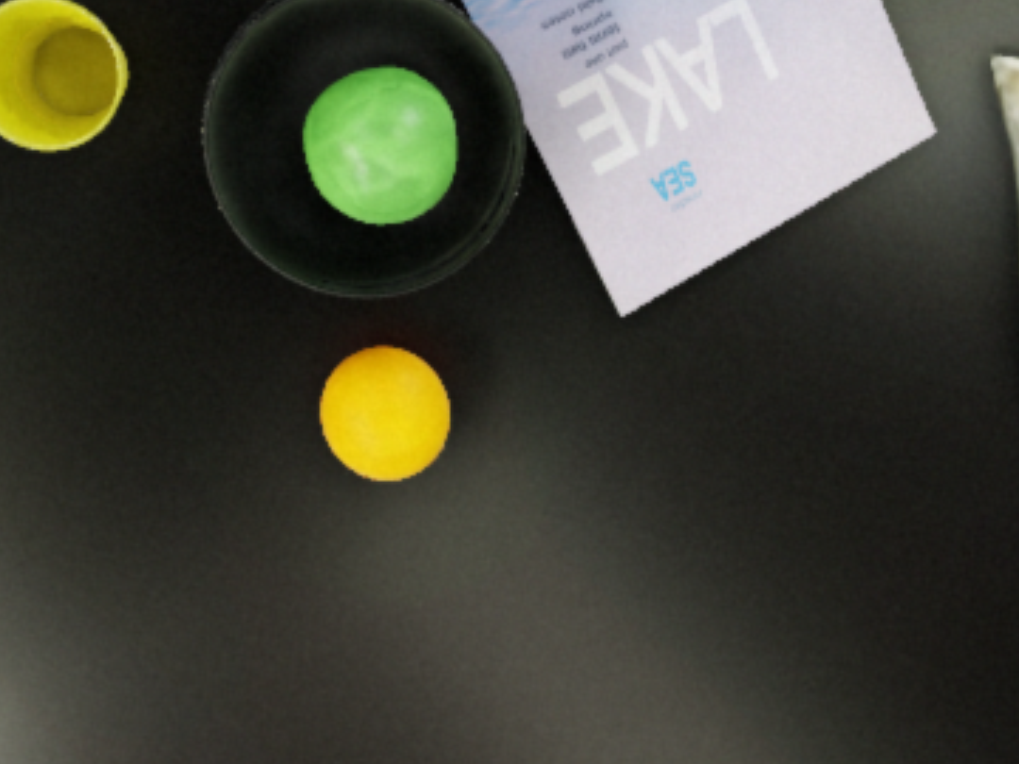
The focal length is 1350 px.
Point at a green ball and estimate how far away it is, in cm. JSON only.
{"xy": [363, 142], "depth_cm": 67.5}
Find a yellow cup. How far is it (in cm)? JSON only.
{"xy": [15, 58], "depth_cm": 73.7}
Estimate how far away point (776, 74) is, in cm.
80.5
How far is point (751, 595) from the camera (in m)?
0.87
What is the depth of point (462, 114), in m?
0.76
